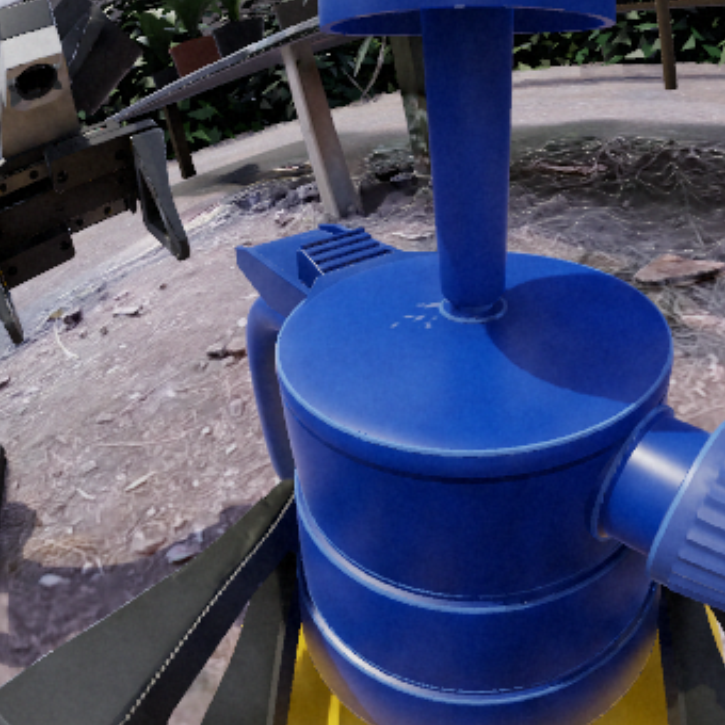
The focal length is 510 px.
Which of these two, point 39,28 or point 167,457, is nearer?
point 39,28

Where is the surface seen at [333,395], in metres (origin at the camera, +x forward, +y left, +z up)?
(0.057, 0.003, -0.004)

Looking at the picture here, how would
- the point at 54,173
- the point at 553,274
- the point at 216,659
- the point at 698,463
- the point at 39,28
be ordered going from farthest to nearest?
1. the point at 216,659
2. the point at 54,173
3. the point at 39,28
4. the point at 553,274
5. the point at 698,463

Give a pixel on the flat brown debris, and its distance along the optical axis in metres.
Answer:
[668, 267], 0.501 metres

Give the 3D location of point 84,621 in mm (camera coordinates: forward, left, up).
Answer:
(310, 210, -196)

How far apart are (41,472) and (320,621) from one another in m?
0.52

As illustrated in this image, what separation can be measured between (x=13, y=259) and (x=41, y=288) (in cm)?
123.5

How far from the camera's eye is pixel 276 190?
4.286 ft

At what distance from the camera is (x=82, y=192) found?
10.13 inches

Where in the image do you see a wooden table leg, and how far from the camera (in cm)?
(297, 69), 85.0 cm

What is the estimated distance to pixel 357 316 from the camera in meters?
0.07

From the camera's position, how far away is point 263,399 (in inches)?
5.79

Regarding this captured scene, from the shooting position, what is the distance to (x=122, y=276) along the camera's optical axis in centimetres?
112.7

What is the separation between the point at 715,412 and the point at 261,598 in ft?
1.27

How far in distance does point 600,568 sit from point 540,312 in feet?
0.12

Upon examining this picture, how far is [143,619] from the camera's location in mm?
62

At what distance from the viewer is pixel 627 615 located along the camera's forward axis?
67 mm

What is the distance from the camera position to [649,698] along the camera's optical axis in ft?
0.26

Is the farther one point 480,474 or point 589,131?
point 589,131
